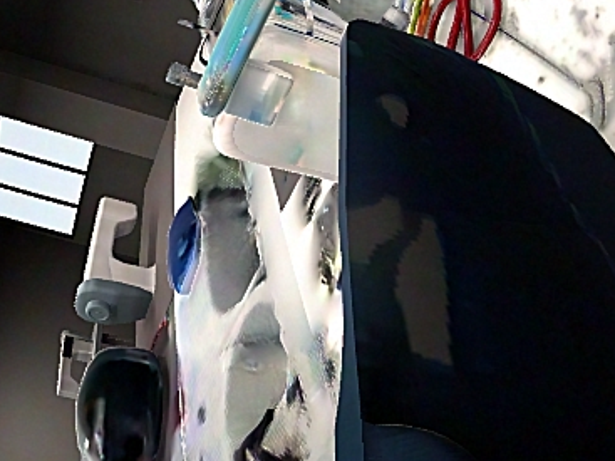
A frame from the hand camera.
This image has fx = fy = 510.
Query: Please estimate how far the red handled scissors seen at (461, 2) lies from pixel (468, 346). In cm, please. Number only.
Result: 42.2
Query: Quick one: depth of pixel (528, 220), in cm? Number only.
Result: 15.1
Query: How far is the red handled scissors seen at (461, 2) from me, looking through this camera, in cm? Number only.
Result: 43.1
